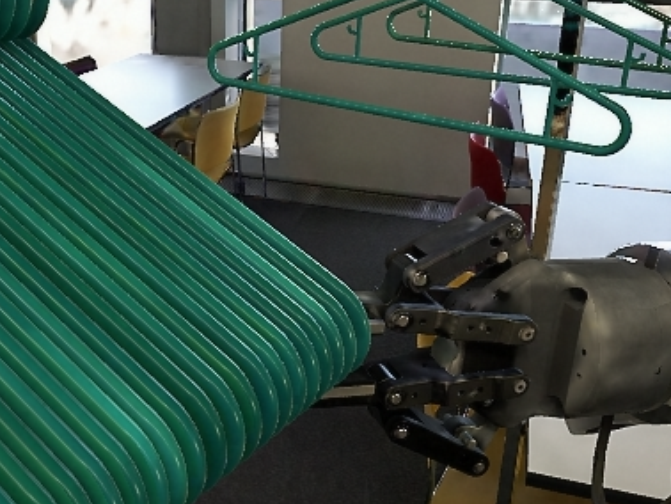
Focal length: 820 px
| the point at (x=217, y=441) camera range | 10.0 inches. |
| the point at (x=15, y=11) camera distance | 14.1 inches. |
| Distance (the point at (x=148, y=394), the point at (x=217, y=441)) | 1.0 inches. |
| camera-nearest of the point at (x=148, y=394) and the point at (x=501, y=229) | The point at (x=148, y=394). |
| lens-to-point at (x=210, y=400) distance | 10.3 inches. |
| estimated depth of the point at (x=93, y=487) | 8.6 inches. |
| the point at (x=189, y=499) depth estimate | 9.9 inches. |
